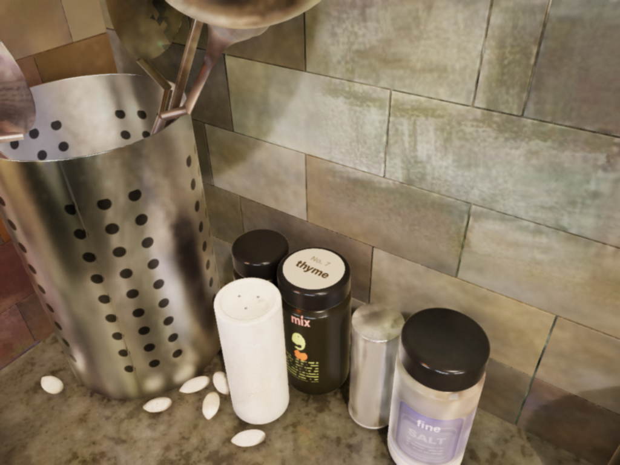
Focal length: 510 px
### Quick one: depth of the spot at pixel (x=223, y=186) (metres)? Answer in a sentence.
Relative to the camera, the spot at pixel (x=223, y=186) sits at a depth of 0.360 m.

### From where this photo was taken, how far away is the white shaker near (x=253, y=378) (metres)? Answer in a sentence.
From the lens, the white shaker near (x=253, y=378) is about 0.291 m away.

### Determine whether the stray seed near (x=56, y=384) or the spot at pixel (x=516, y=38) is closer to the camera. Answer in a sentence.
Of the stray seed near (x=56, y=384) and the spot at pixel (x=516, y=38), the camera is closer to the spot at pixel (x=516, y=38).

### How far is the spot at pixel (x=313, y=315) to the stray seed near (x=56, y=384) (metres)? Answer in a sentence.
The spot at pixel (x=313, y=315) and the stray seed near (x=56, y=384) sit about 0.188 m from each other.

### Which is farther from the spot the photo was taken from, the spot at pixel (x=197, y=353) or the spot at pixel (x=313, y=315)? Answer in a sentence.
For the spot at pixel (x=197, y=353) versus the spot at pixel (x=313, y=315), the deeper object is the spot at pixel (x=197, y=353).

### Estimate the distance between the camera and the spot at pixel (x=531, y=453). I need it in metres. Answer in a sentence.
The spot at pixel (x=531, y=453) lies at roughly 0.301 m from the camera.

